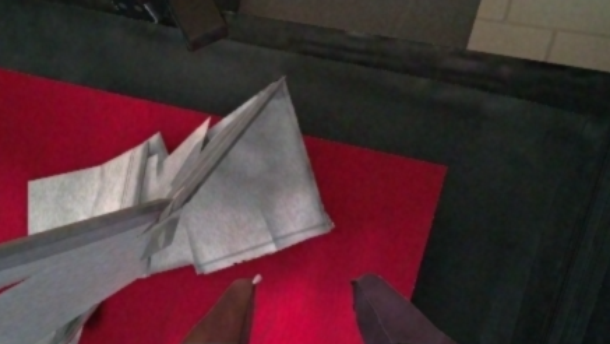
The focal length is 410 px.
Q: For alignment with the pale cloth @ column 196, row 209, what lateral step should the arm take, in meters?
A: left: 0.065
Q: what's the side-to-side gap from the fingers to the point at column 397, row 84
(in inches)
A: right: 3.6
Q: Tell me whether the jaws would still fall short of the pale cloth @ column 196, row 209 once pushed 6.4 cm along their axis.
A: Yes
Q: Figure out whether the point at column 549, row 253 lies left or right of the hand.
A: right
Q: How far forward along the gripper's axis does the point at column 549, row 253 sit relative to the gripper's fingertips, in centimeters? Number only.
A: 14.2
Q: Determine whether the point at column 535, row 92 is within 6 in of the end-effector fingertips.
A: No
